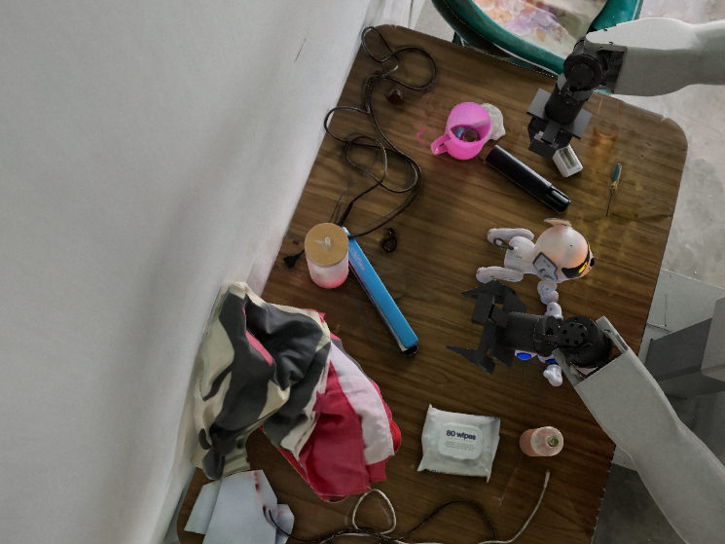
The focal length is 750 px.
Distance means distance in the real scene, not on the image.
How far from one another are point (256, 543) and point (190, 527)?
11.9 centimetres

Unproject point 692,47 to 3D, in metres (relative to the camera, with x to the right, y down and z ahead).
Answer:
(0.504, -0.344, 1.121)

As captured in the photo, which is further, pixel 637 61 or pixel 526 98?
pixel 526 98

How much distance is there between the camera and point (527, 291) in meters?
1.42

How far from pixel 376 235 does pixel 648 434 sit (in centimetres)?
64.5

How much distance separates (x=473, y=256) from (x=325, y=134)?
14.96 inches

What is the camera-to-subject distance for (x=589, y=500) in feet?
4.34

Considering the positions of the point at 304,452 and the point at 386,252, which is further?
the point at 386,252

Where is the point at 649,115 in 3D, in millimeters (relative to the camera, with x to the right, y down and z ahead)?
(589, -321, 1507)

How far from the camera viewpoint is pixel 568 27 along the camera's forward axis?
1757 millimetres

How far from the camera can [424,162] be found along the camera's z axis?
147.7cm

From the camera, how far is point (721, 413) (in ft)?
5.57

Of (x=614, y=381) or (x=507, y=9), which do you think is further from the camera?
(x=507, y=9)

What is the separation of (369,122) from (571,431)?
0.71 m

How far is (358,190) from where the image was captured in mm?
1461

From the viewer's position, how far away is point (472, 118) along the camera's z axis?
145.7 cm

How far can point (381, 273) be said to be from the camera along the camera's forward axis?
142.1 cm
